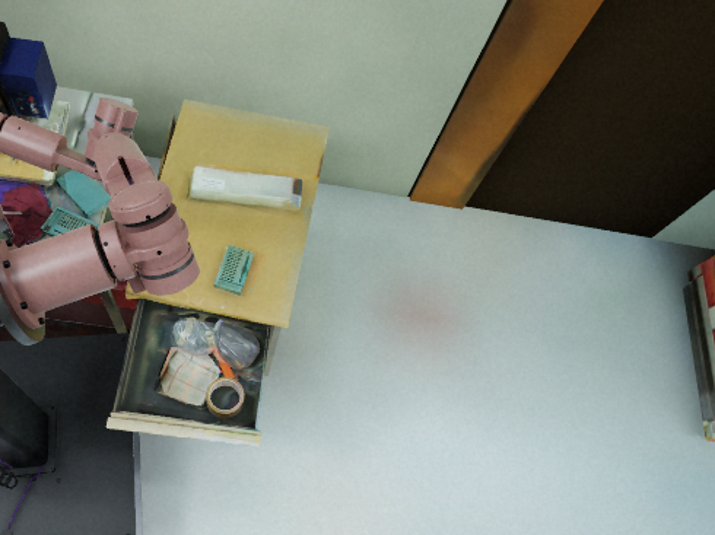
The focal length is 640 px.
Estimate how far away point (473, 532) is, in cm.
205.9
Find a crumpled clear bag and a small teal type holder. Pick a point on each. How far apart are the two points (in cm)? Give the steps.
Crumpled clear bag: at (190, 334), depth: about 164.4 cm
Small teal type holder: at (237, 261), depth: about 161.2 cm
Difference across the image: about 22.2 cm
Depth difference = 164.4 - 161.2 = 3.2 cm
Straight-line distance = sqrt(difference across the image^2 + depth difference^2) = sqrt(22.2^2 + 3.2^2) = 22.4 cm
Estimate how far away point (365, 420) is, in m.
2.15
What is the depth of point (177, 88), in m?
2.07
